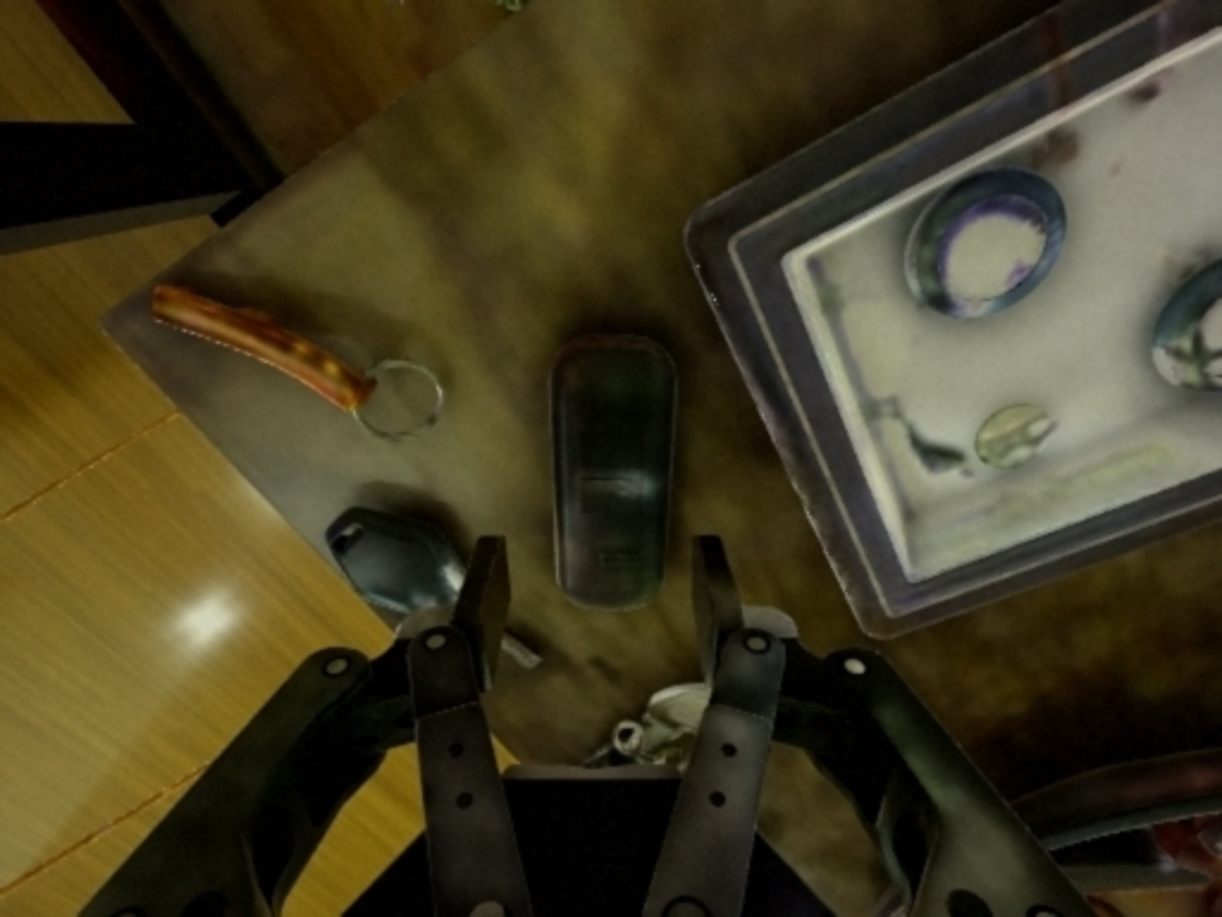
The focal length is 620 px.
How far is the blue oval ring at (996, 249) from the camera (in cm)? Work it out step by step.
True size ≈ 3.5 cm
Opposite edges: (938, 194), (1033, 289)
Size in pixels = √((1033 − 938)² + (289 − 194)²) = 134 px
Distance = focal length × true size / size in pixels = 620 × 3.5 / 134 = 16.2 cm
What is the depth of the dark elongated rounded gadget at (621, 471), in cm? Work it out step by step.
True size ≈ 3.6 cm
Opposite edges: (551, 471), (672, 471)
Size in pixels = 672 − 551 = 121 px
Distance = focal length × true size / size in pixels = 620 × 3.6 / 121 = 18.4 cm
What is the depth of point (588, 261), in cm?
16.7
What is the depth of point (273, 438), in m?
0.193
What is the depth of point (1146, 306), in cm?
16.7
